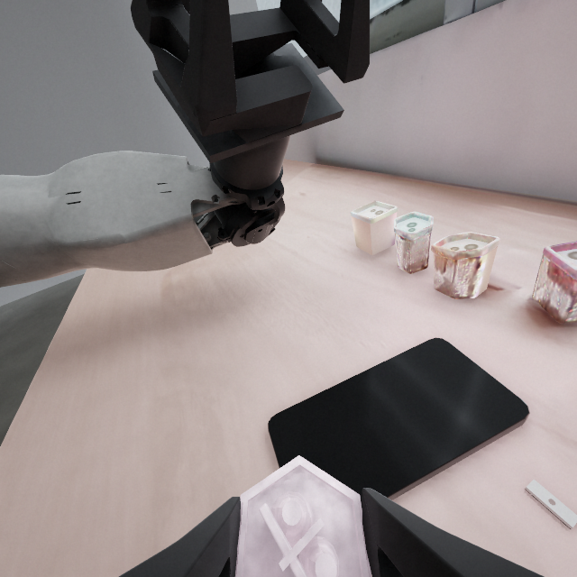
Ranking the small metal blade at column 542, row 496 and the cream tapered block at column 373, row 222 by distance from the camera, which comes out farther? Probably the cream tapered block.
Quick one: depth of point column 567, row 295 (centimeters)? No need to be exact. About 19 centimeters.
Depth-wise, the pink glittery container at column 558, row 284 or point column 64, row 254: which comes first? the pink glittery container at column 558, row 284
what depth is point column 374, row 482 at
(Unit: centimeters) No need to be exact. Estimated at 14 centimeters.
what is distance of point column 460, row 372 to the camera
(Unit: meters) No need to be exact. Somewhere near 0.18 meters.
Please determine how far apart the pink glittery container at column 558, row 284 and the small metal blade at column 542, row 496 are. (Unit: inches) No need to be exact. I get 6 inches.
